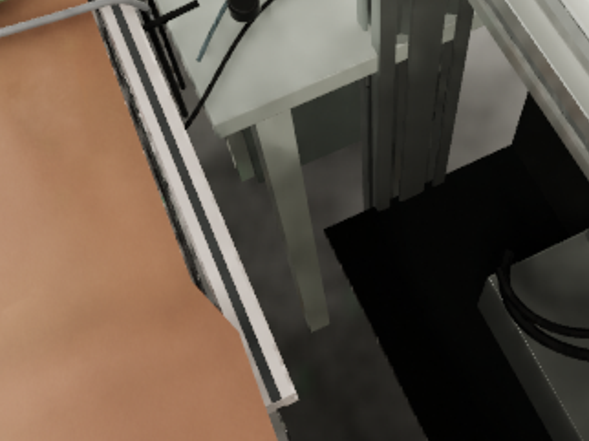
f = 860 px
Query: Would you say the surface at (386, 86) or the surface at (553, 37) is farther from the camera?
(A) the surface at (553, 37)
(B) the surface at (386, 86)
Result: B
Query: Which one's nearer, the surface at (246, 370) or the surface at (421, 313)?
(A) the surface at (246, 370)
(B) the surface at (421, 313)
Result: A
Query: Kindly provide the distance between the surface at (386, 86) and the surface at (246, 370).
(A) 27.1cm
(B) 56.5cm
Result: A
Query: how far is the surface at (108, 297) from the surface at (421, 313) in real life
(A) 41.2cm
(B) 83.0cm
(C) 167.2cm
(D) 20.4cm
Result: A
